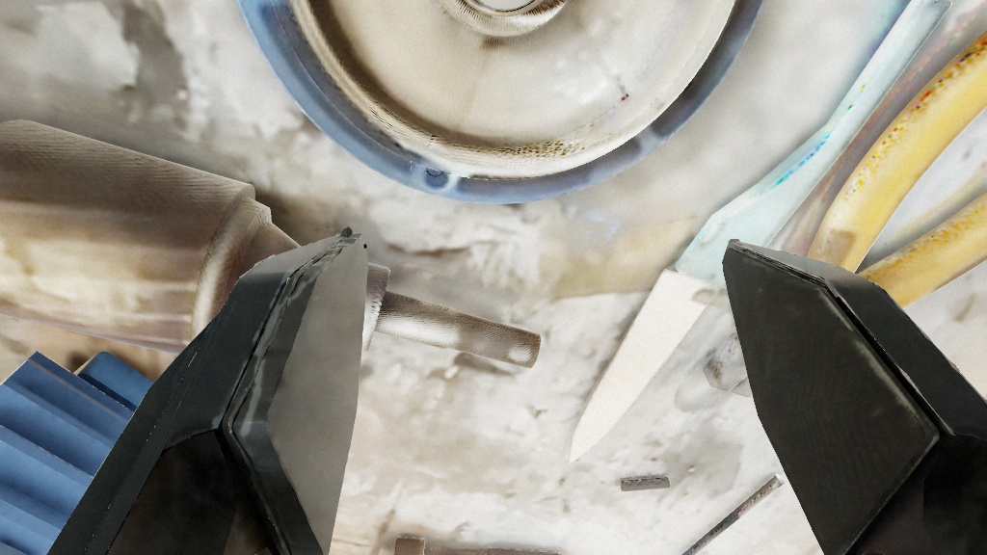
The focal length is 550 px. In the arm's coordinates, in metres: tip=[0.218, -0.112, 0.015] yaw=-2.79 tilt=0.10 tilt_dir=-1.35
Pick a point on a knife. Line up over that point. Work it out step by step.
Knife: pixel (619, 381)
Going straight down, the gripper lands at: (527, 175)
Error right in the picture ≈ 0.037 m
Error up in the picture ≈ -0.082 m
Picture right, in the arm's axes = (cos(yaw), sin(yaw)) = (cos(-2.79), sin(-2.79)) = (-0.939, -0.344)
Picture up, in the arm's axes = (-sin(yaw), cos(yaw)) = (0.344, -0.939)
Move = error right · picture right + error up · picture up = 0.037 · (-0.939, -0.344) + (-0.082) · (0.344, -0.939) = (-0.063, 0.064) m
New position = tip + move = (0.218, -0.112) + (-0.063, 0.064) = (0.155, -0.048) m
Length of the move = √((-0.063)² + 0.064²) = 0.090 m
Lined up before the move (within 0.02 m)? 0.090 ≥ 0.02, so no
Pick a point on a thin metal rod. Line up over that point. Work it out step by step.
Thin metal rod: pixel (770, 488)
Going straight down, the gripper lands at: (527, 175)
Error right in the picture ≈ 0.107 m
Error up in the picture ≈ -0.141 m
Picture right, in the arm's axes = (cos(yaw), sin(yaw)) = (cos(-2.79), sin(-2.79)) = (-0.939, -0.344)
Picture up, in the arm's axes = (-sin(yaw), cos(yaw)) = (0.344, -0.939)
Move = error right · picture right + error up · picture up = 0.107 · (-0.939, -0.344) + (-0.141) · (0.344, -0.939) = (-0.149, 0.096) m
New position = tip + move = (0.218, -0.112) + (-0.149, 0.096) = (0.069, -0.016) m
Length of the move = √((-0.149)² + 0.096²) = 0.177 m
Lined up before the move (within 0.02 m)? 0.177 ≥ 0.02, so no
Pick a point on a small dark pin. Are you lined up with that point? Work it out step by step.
Small dark pin: pixel (654, 482)
Going straight down, the gripper lands at: (527, 175)
Error right in the picture ≈ 0.059 m
Error up in the picture ≈ -0.138 m
Picture right, in the arm's axes = (cos(yaw), sin(yaw)) = (cos(-2.79), sin(-2.79)) = (-0.939, -0.344)
Picture up, in the arm's axes = (-sin(yaw), cos(yaw)) = (0.344, -0.939)
Move = error right · picture right + error up · picture up = 0.059 · (-0.939, -0.344) + (-0.138) · (0.344, -0.939) = (-0.103, 0.109) m
New position = tip + move = (0.218, -0.112) + (-0.103, 0.109) = (0.115, -0.003) m
Length of the move = √((-0.103)² + 0.109²) = 0.150 m
Lined up (within 0.02 m)? 0.150 ≥ 0.02, so no
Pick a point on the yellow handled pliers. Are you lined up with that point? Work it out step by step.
Yellow handled pliers: pixel (887, 176)
Going straight down, the gripper lands at: (527, 175)
Error right in the picture ≈ 0.096 m
Error up in the picture ≈ -0.002 m
Picture right, in the arm's axes = (cos(yaw), sin(yaw)) = (cos(-2.79), sin(-2.79)) = (-0.939, -0.344)
Picture up, in the arm's axes = (-sin(yaw), cos(yaw)) = (0.344, -0.939)
Move = error right · picture right + error up · picture up = 0.096 · (-0.939, -0.344) + (-0.002) · (0.344, -0.939) = (-0.091, -0.031) m
New position = tip + move = (0.218, -0.112) + (-0.091, -0.031) = (0.127, -0.143) m
Length of the move = √((-0.091)² + (-0.031)²) = 0.096 m
Lined up (within 0.02 m)? 0.096 ≥ 0.02, so no
